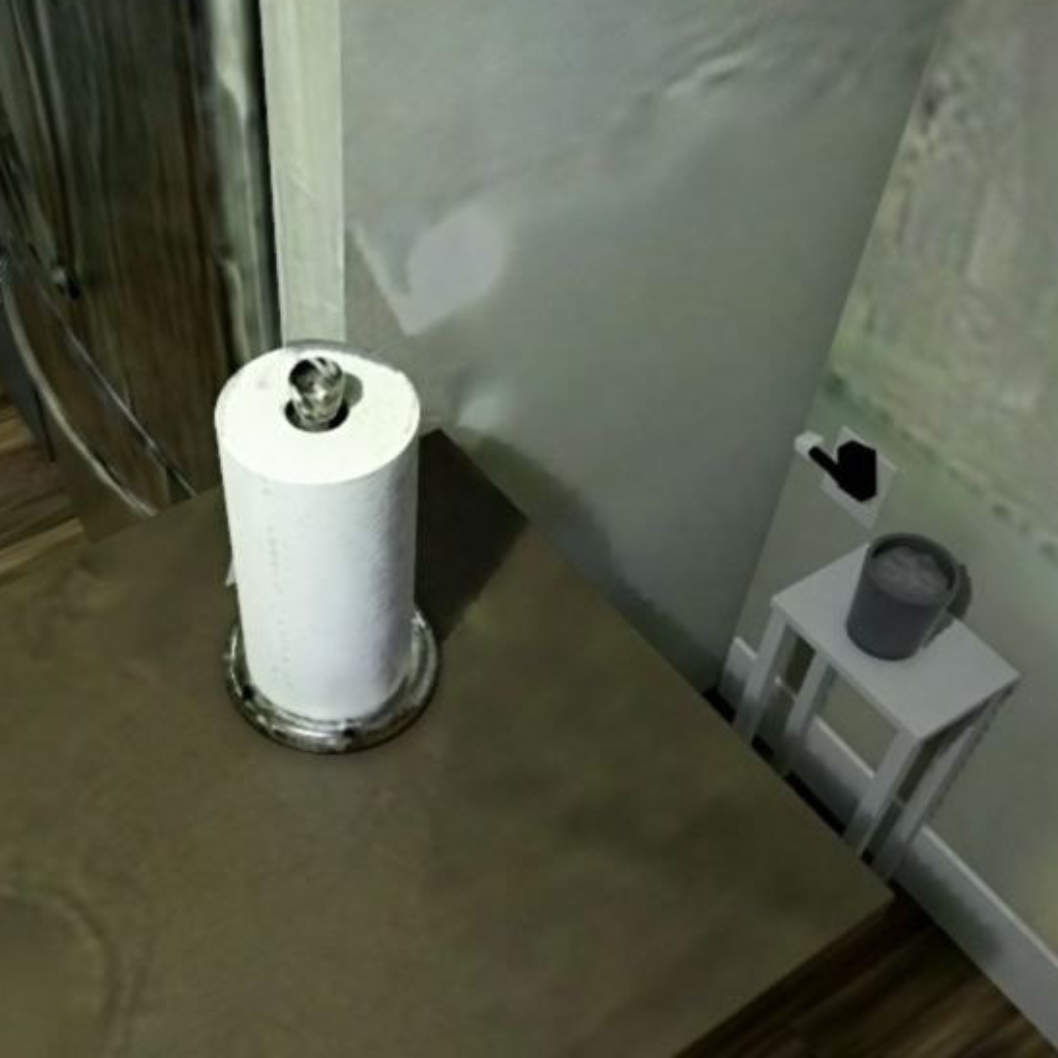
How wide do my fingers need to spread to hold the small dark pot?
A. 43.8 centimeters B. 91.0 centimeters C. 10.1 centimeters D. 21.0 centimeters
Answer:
C.
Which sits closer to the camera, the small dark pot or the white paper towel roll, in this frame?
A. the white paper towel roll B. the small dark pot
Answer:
A.
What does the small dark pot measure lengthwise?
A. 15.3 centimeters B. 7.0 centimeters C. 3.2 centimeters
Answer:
A.
